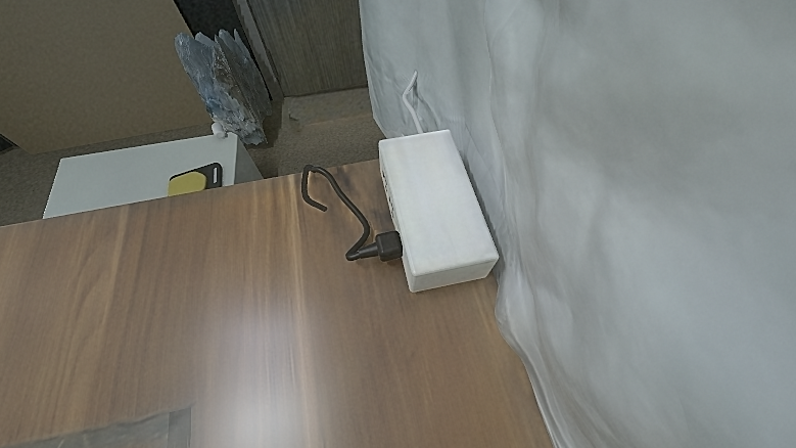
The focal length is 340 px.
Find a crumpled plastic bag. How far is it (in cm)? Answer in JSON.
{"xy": [213, 66], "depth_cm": 116.5}
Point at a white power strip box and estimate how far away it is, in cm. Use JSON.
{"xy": [425, 177], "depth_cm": 30.1}
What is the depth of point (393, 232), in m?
0.294
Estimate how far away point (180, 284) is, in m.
0.312
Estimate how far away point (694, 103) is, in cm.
10.3
